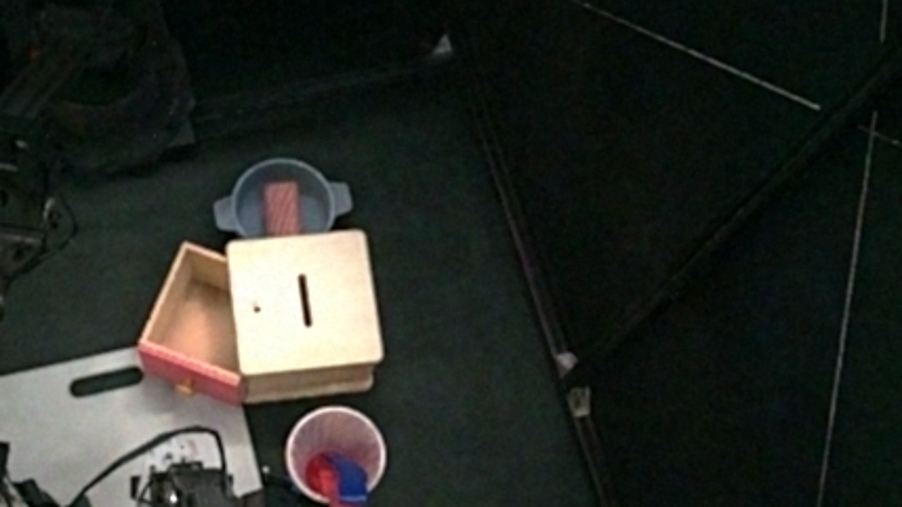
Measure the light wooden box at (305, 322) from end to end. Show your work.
Real span ≈ 18.1 cm
Edge pixels: (296, 235), (314, 395)
Apparent span = √((314 − 296)² + (395 − 235)²) = 161 px
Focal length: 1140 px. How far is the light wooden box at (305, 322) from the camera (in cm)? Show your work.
Distance = focal length × real span ÷ apparent span = 1140 × 18.1 ÷ 161 = 128.2 cm
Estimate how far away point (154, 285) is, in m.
1.293
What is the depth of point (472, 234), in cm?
134.9
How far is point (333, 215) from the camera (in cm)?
128.1
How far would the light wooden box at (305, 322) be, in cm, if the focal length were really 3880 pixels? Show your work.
Distance = focal length × real span ÷ apparent span = 3880 × 18.1 ÷ 161 = 436.2 cm
